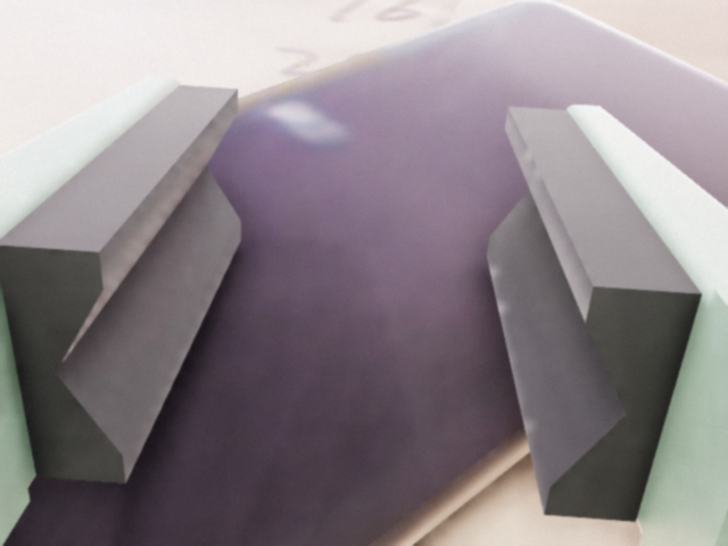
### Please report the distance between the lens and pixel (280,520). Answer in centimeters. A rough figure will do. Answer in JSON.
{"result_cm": 8}

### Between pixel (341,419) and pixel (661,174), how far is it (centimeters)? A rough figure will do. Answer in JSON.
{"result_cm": 4}

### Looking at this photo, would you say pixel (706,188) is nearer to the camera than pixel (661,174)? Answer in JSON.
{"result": false}

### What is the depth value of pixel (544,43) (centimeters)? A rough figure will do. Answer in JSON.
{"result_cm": 15}

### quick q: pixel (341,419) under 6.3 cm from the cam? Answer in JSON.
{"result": false}

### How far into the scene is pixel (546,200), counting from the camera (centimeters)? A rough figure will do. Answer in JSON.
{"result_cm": 7}

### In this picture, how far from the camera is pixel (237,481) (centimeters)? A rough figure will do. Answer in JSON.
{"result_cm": 8}

